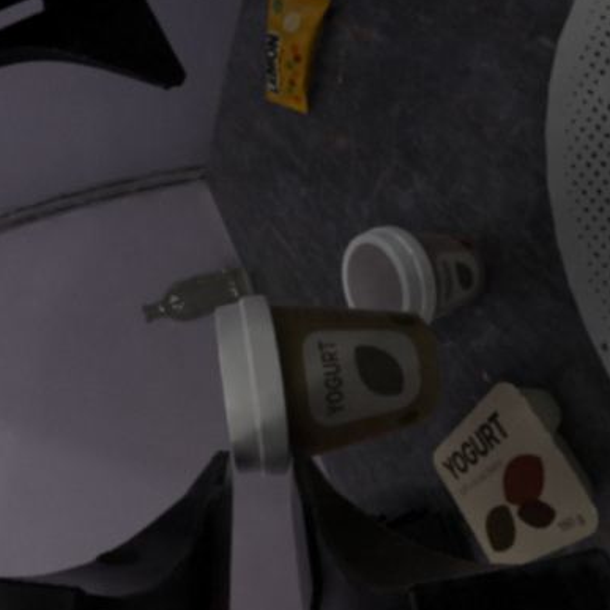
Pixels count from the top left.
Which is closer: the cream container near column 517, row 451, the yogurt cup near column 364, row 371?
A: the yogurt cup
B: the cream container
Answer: A
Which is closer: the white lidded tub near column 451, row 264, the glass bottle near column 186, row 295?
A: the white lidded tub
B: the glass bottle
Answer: A
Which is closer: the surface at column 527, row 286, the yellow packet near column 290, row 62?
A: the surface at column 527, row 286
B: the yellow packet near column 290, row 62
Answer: A
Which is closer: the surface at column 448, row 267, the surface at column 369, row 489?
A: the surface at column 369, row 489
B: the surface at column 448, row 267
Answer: B
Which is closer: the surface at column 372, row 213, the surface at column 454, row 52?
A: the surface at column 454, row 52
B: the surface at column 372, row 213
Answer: A
